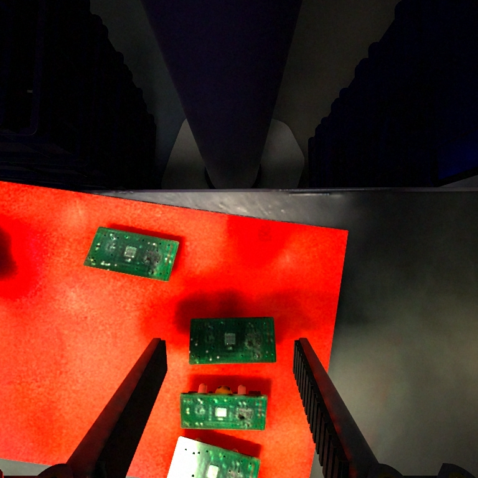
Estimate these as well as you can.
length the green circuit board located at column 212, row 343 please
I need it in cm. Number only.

5.7

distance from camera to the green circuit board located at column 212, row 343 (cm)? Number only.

15.8

